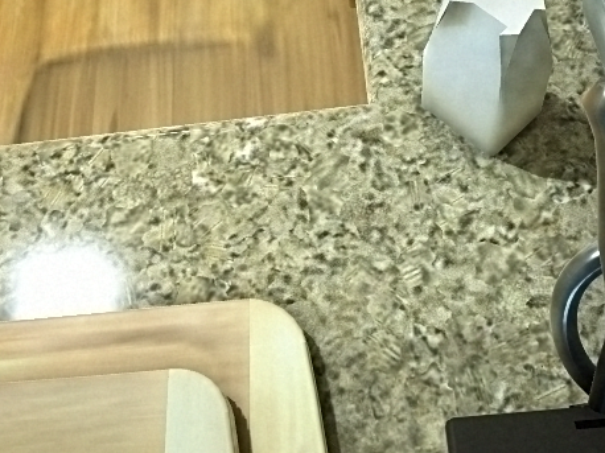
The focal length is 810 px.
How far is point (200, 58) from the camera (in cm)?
160.9
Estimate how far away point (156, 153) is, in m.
0.511
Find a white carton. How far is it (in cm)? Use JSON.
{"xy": [486, 93], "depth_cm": 45.5}
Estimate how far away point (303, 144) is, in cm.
51.0
